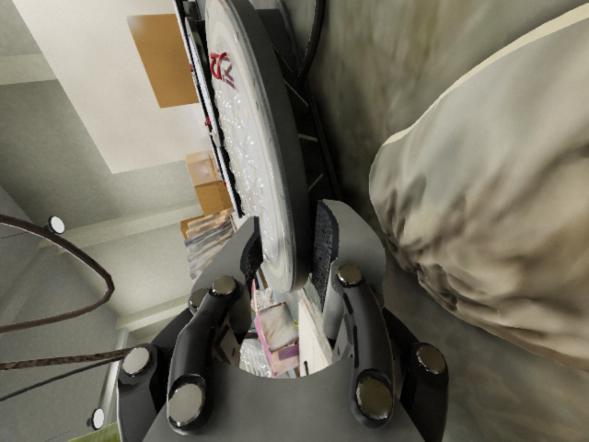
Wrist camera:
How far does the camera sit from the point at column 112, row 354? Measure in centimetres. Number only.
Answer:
58.6
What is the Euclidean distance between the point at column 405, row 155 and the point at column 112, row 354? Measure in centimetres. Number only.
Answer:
78.8
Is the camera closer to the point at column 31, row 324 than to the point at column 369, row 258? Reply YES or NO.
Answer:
NO
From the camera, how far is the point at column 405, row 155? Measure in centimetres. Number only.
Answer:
7.5
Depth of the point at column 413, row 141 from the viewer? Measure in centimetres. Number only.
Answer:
7.1
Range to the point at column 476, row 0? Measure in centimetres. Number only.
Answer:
5.9
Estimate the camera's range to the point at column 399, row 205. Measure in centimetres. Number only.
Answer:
7.9
